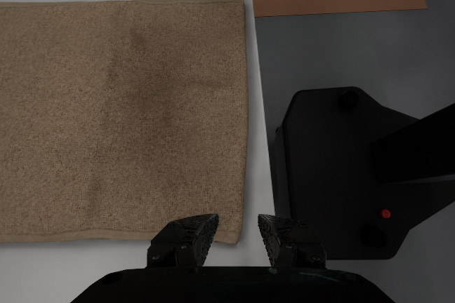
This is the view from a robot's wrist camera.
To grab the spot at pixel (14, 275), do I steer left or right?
left
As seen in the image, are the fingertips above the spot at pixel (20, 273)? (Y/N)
Y
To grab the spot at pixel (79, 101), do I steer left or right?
left
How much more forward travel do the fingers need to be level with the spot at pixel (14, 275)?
2.7 cm
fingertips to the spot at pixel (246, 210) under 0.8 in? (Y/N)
N
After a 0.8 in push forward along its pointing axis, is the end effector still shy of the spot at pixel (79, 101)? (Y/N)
Y
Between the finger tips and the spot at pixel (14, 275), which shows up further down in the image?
the spot at pixel (14, 275)
